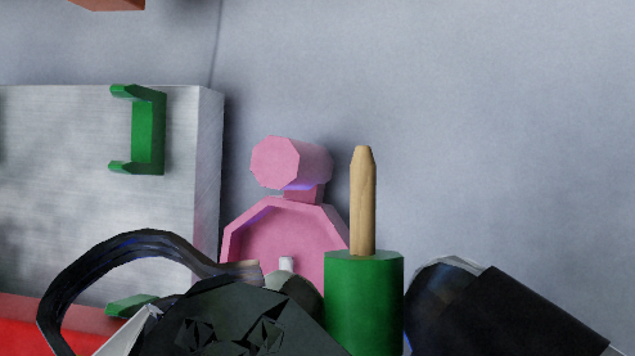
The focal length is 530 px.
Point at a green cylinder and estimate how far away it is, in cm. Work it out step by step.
Pixel: (375, 323)
Edges: (324, 254), (402, 254)
Apparent size = 402 - 324 = 78 px
Actual size ~ 1.8 cm
Distance = focal length * actual size / apparent size = 530 * 1.8 / 78 = 12.2 cm
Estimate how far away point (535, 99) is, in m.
0.190
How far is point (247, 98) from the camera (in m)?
0.227
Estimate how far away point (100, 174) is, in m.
0.227
